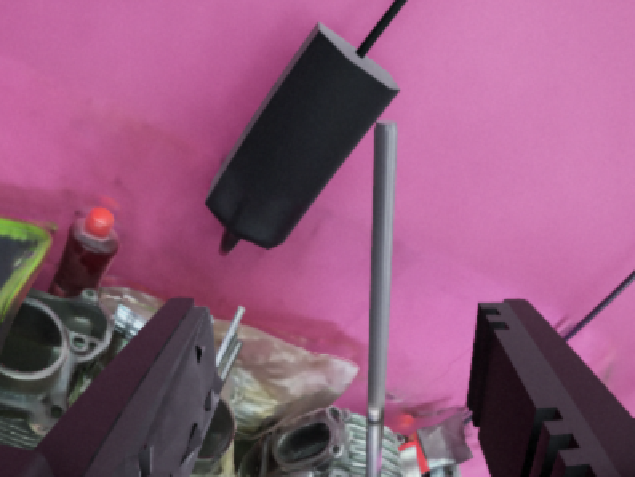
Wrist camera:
Prompt: How far are the surface at (543, 418) and the red capped bottle near (72, 276) from each other in centimeters? A rough figure will do. Return JSON.
Response: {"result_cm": 37}

Prompt: Work out how far the surface at (375, 196) is from the camera's viewpoint. In centimeters, please. A rough figure will do. Return JSON.
Response: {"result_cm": 10}

Prompt: Given the red capped bottle near (72, 276) and the black rectangular box near (327, 90), return the one closer to the camera. Return JSON.
Response: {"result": "black rectangular box"}

Prompt: what is distance of the grey rod near (386, 130) to the camera
In centimeters, please. A rough figure will do. Return JSON.
Response: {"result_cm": 10}

Prompt: Is the surface at (333, 88) farther from the camera than the surface at (379, 336), or is it the other way around? Return JSON.
Response: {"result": "surface at (333, 88)"}

Prompt: What depth would a depth sensor at the camera report for the surface at (240, 218) in centimeters? A rough figure will do. Return JSON.
Response: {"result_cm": 31}

